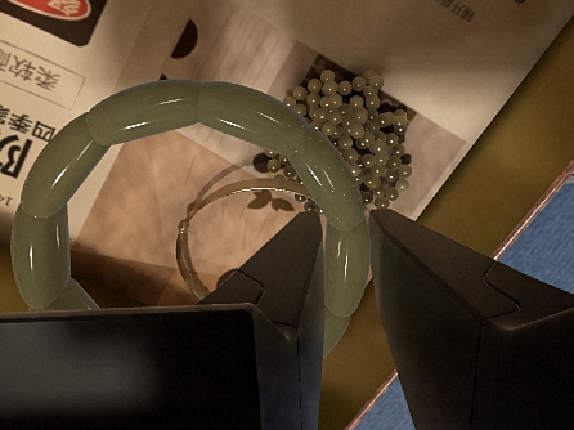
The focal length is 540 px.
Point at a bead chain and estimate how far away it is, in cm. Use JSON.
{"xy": [359, 117], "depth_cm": 16.2}
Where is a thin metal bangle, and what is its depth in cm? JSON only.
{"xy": [246, 183], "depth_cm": 16.8}
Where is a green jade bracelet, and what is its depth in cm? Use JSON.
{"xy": [37, 234], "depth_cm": 9.4}
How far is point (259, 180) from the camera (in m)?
0.168
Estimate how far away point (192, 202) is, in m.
0.186
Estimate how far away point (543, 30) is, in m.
0.164
